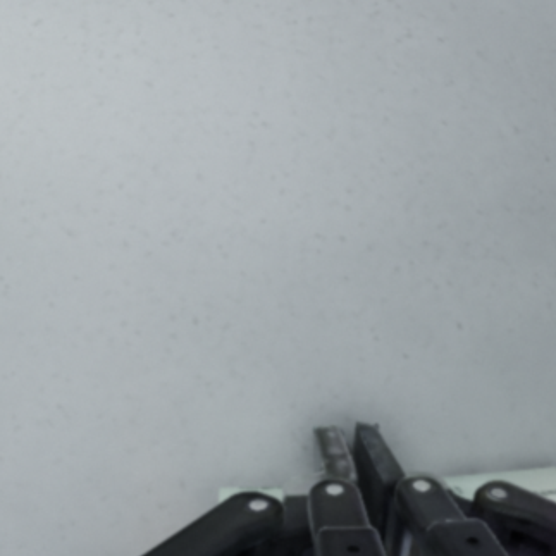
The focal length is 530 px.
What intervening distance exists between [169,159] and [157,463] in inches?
4.04

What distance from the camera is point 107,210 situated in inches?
6.82

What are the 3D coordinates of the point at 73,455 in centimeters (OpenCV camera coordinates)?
(-6.9, 5.8, 16.2)

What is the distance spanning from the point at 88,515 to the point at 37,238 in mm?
98

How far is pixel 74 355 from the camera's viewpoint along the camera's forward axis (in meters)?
0.167

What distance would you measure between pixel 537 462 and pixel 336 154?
132mm

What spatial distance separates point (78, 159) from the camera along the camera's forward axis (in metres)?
0.175

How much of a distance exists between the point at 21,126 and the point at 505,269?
18.0 centimetres

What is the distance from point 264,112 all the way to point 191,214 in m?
0.044

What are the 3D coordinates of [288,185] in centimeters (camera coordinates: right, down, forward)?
(0.4, -3.1, 17.8)

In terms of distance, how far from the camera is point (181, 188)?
0.577ft

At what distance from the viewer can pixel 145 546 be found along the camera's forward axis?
0.160 meters

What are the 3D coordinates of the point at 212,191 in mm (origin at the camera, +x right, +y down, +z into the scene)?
(-21, -29, 176)

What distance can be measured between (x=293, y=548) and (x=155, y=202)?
0.118m

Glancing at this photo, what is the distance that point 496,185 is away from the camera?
0.184 m

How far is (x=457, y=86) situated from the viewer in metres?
0.188

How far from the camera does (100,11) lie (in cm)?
18.3

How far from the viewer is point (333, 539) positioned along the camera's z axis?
0.088 m
